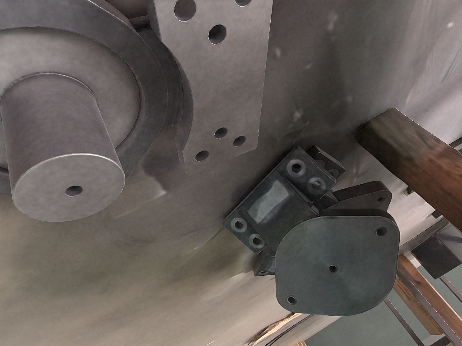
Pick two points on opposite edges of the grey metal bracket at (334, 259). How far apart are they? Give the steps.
Actual span ≈ 20.0 cm
Endpoints: (258, 184), (380, 303)
Span in the image = √((380 - 258)² + (303 - 184)²) = 170 px
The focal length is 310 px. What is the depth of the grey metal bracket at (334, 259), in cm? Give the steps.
Depth = focal length × actual span / span in the image = 310 × 20.0 / 170 = 36.5 cm
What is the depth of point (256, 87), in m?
0.209
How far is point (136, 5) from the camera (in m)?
0.177
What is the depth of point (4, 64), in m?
0.156
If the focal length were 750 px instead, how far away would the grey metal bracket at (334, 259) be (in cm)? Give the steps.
Depth = focal length × actual span / span in the image = 750 × 20.0 / 170 = 88.2 cm
